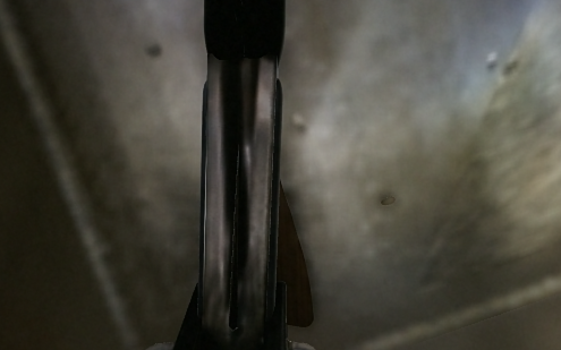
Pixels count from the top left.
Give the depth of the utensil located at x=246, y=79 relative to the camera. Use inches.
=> Roughly 4.8 inches
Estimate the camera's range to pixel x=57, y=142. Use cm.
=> Roughly 19.0 centimeters
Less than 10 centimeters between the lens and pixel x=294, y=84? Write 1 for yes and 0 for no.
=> 0
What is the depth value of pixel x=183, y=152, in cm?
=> Roughly 19.7 centimeters
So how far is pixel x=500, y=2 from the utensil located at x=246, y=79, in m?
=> Roughly 0.190 meters
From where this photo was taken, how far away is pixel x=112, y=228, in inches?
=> Roughly 7.8 inches
